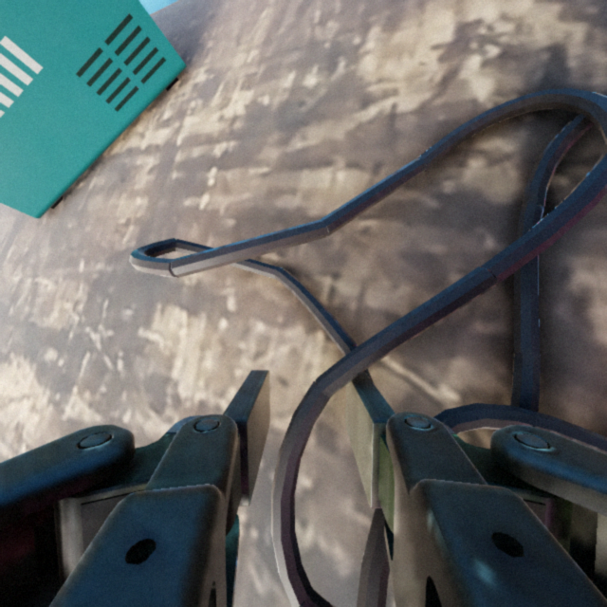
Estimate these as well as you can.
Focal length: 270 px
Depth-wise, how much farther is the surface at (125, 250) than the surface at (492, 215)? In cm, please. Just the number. 10.4
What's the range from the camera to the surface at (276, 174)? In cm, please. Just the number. 17.8
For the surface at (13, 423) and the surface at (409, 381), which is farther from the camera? surface at (13, 423)
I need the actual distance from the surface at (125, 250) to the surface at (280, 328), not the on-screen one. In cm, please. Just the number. 16.5
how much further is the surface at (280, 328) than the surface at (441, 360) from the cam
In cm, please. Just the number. 3.4
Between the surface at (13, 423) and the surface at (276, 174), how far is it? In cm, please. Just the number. 28.3
